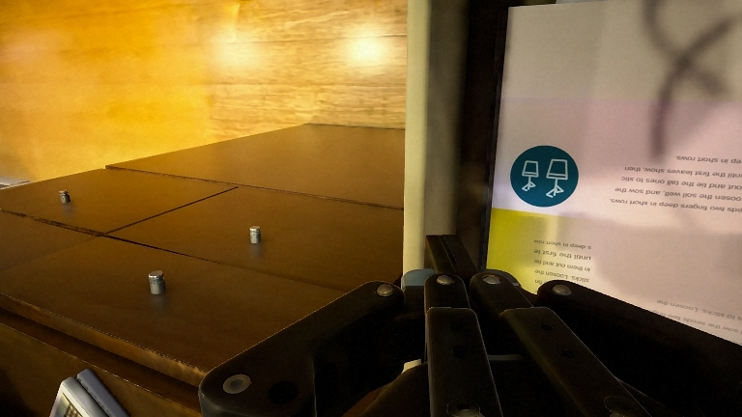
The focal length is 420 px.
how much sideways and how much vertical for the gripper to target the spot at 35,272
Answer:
left by 346 mm / down by 109 mm
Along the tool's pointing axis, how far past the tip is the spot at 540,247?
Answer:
72 mm
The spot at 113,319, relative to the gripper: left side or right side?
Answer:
left
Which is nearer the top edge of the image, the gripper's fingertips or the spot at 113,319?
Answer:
the gripper's fingertips
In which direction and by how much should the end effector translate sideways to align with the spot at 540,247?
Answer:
right by 71 mm
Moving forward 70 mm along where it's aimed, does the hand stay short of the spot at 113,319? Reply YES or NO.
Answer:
YES
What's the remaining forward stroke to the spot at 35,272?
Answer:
198 mm
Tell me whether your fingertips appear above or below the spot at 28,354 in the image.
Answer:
above
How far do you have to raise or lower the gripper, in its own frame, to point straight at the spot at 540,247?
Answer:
down by 27 mm
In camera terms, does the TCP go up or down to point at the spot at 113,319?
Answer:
down
